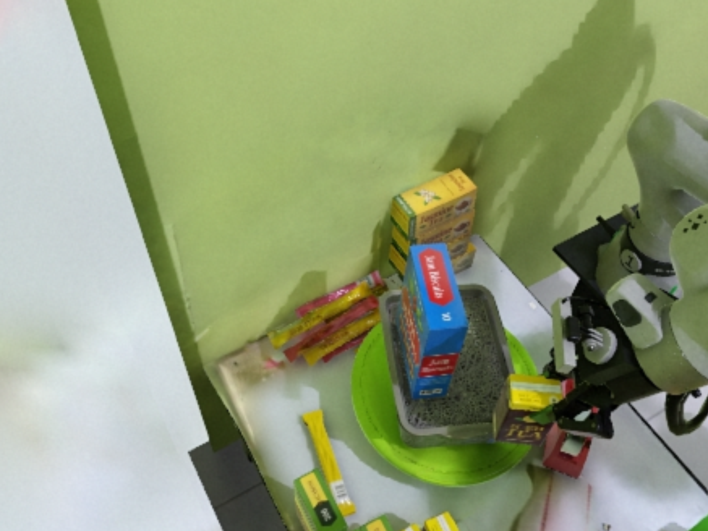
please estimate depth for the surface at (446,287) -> 93.7cm
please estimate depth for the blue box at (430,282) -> 94.1cm
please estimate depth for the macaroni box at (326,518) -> 97.1cm
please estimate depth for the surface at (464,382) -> 108.0cm
